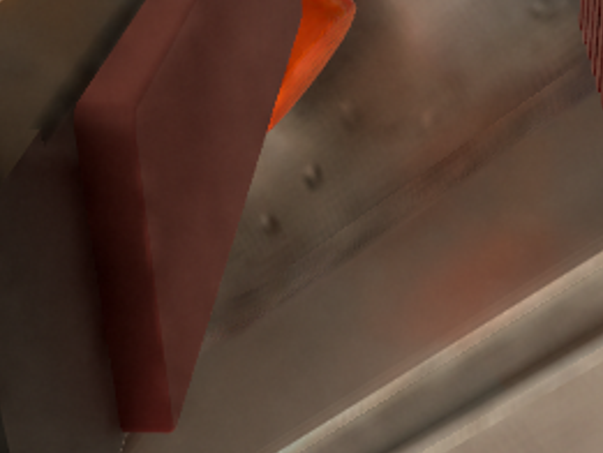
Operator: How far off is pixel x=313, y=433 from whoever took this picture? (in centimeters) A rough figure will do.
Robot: 19
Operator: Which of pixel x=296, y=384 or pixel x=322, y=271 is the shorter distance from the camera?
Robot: pixel x=296, y=384
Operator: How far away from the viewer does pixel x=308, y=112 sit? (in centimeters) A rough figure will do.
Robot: 30
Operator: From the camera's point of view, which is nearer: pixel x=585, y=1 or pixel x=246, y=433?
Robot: pixel x=585, y=1
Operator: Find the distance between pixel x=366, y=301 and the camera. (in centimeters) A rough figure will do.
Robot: 24
